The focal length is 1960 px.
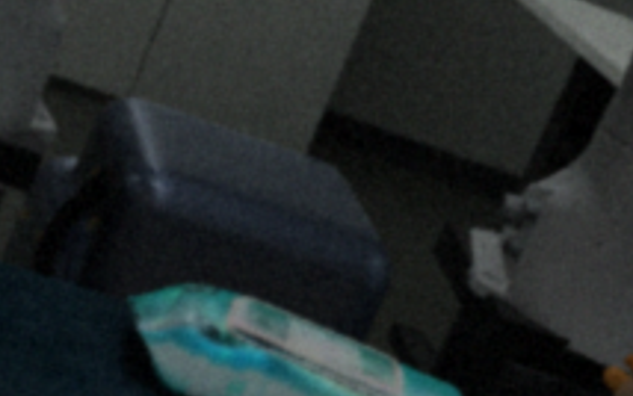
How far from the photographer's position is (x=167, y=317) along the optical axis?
1035mm

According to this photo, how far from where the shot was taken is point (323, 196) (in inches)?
55.91

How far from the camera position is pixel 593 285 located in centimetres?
134.4

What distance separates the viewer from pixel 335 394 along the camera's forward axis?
1026 mm

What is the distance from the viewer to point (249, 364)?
40.26 inches

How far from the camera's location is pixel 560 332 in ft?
4.42

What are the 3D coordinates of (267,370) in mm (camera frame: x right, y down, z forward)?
(-25, 90, 1023)

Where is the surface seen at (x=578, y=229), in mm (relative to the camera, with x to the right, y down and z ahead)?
(179, 21, 1352)

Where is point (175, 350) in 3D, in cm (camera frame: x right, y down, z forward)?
(-7.3, 7.9, 102.1)

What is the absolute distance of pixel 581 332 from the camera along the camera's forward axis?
4.409 ft

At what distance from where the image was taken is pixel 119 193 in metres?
1.32

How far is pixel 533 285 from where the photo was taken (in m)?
1.36
